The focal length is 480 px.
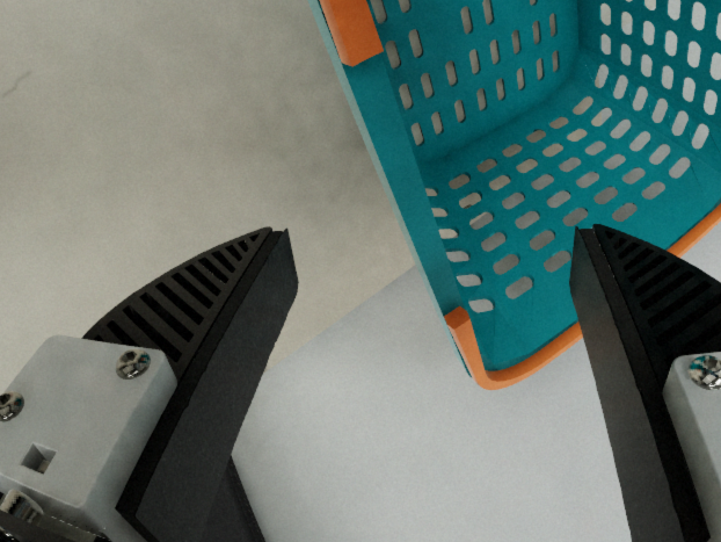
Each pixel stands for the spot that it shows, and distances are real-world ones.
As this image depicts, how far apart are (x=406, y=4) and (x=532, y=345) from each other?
22.3cm

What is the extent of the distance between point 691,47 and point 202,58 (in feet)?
1.732

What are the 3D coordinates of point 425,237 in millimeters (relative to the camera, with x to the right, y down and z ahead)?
(22, -11, 161)

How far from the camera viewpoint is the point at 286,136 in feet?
0.960

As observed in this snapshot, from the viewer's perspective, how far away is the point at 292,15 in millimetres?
240

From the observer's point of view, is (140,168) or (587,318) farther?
(140,168)

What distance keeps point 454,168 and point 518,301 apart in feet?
0.380

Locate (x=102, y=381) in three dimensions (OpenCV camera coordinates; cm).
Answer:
(-4.7, 2.0, 7.7)

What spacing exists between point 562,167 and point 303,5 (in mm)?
294

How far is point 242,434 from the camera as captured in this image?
42.0 centimetres

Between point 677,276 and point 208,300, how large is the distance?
0.354 feet

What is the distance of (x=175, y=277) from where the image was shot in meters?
0.119

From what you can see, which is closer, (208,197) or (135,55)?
(135,55)

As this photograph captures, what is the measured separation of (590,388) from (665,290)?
25.6 centimetres

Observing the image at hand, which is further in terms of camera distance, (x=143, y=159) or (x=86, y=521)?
(x=143, y=159)

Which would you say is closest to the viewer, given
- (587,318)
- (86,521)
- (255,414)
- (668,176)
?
(86,521)

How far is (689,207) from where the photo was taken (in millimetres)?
283

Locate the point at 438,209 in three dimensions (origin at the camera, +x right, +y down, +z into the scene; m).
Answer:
(0.066, -0.052, 0.398)

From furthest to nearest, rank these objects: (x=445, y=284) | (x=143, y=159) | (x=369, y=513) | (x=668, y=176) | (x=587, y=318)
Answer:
(x=369, y=513), (x=668, y=176), (x=143, y=159), (x=445, y=284), (x=587, y=318)

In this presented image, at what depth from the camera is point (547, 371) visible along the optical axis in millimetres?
334

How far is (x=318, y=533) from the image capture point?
345 mm

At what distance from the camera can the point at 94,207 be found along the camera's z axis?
0.265 metres

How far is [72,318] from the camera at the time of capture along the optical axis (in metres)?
0.309
